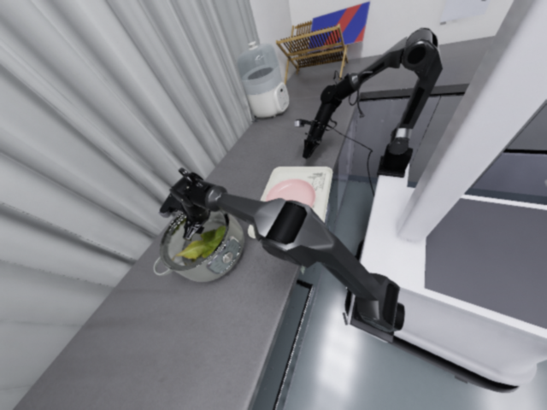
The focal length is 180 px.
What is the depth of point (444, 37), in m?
1.16
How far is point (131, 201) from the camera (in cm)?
68.1
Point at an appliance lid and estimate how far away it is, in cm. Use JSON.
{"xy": [266, 61], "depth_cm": 94.7}
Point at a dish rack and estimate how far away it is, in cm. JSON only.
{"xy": [289, 39], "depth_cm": 118.5}
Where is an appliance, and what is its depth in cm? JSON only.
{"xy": [254, 89], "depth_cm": 104.8}
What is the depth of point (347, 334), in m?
1.06
